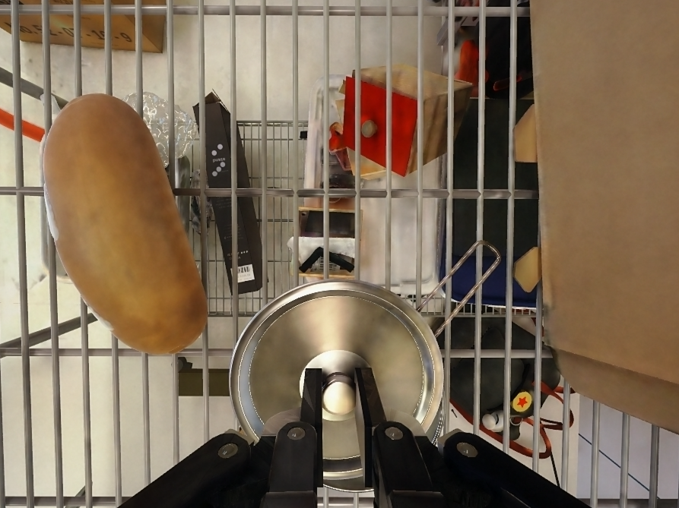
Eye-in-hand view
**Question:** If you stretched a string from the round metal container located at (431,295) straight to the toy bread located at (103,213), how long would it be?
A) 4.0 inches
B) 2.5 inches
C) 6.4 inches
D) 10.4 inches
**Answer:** C

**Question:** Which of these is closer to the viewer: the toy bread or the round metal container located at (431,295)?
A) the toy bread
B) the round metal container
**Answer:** A

